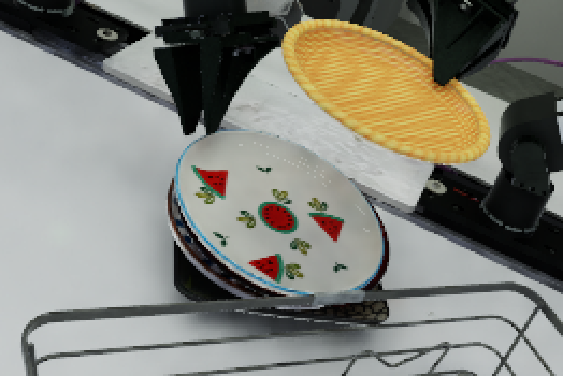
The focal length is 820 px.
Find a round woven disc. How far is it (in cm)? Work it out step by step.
Pixel: (370, 71)
Endpoints: (288, 30), (478, 156)
Span in the image = sqrt((478 - 288)^2 + (156 - 30)^2) = 228 px
Actual span ≈ 17.6 cm
Depth = focal length * actual span / span in the image = 820 * 17.6 / 228 = 63.3 cm
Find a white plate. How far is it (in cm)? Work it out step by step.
Pixel: (295, 243)
Endpoints: (176, 163), (380, 265)
Span in the image = sqrt((380 - 176)^2 + (265 - 163)^2) = 228 px
Actual span ≈ 20.2 cm
Depth = focal length * actual span / span in the image = 820 * 20.2 / 228 = 72.6 cm
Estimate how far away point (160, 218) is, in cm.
78.5
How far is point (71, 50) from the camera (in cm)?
99.2
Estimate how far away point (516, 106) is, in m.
0.878
